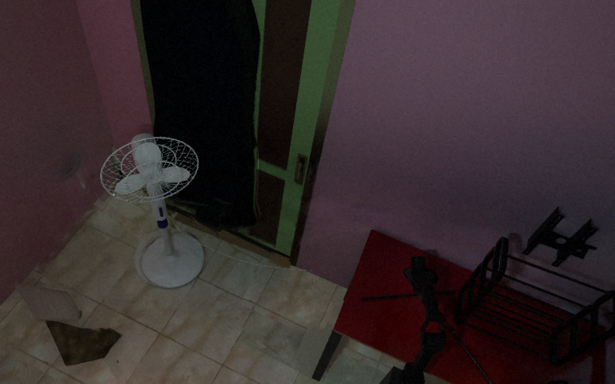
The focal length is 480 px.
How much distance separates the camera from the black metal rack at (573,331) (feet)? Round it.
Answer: About 7 ft.
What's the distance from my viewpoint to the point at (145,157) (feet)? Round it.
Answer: About 7 ft.
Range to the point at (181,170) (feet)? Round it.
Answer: About 7 ft.
